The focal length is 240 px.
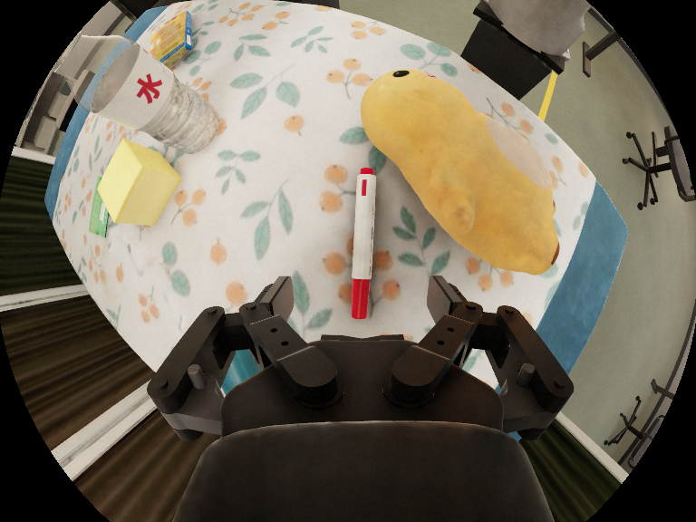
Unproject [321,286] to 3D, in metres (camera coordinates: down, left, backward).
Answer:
(0.025, 0.026, -0.236)

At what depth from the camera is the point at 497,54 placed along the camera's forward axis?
0.819 ft

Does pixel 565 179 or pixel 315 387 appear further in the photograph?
pixel 565 179

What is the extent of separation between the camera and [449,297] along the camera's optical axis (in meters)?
0.112

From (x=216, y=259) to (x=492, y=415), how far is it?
26.8 centimetres

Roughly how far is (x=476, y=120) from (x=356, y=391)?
17.2 centimetres

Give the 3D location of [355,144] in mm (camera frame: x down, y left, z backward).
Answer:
(-117, -8, -226)

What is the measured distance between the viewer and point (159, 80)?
0.374ft

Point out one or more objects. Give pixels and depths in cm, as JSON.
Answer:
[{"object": "yellow plush toy", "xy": [468, 182], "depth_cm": 13.5}, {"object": "clear water bottle", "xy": [159, 108], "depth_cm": 13.1}, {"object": "yellow cube", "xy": [142, 176], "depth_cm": 17.4}]

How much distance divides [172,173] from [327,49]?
239 millimetres

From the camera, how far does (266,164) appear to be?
0.757 feet

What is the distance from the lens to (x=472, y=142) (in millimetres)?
130

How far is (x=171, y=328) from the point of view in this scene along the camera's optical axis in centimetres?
24.8

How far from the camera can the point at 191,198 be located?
236mm

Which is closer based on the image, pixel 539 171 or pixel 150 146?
pixel 539 171

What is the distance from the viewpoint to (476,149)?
0.422ft

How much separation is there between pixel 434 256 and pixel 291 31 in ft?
1.130

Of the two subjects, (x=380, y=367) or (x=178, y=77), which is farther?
(x=178, y=77)
